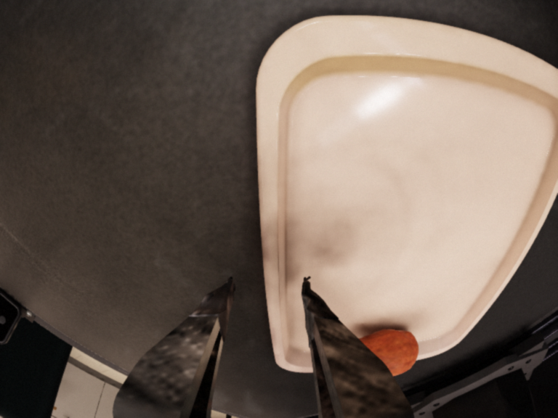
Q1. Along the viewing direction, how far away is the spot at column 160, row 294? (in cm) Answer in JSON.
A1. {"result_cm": 15.7}

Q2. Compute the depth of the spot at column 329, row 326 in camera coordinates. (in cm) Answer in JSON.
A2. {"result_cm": 9.4}

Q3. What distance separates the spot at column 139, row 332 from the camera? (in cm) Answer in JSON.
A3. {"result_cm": 19.0}

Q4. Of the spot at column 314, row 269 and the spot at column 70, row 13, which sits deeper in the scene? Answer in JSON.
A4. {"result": "spot at column 314, row 269"}

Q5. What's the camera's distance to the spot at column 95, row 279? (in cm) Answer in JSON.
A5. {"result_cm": 15.3}

